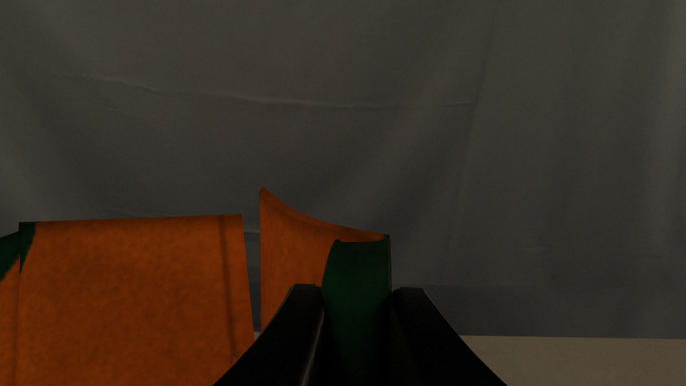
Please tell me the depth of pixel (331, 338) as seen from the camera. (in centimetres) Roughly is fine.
11 centimetres

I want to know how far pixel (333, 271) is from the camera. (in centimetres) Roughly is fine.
11 centimetres

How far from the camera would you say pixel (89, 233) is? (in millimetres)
222 millimetres

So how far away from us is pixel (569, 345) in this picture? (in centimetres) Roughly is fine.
83 centimetres

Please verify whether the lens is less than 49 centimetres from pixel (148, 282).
yes

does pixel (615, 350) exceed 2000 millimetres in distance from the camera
no

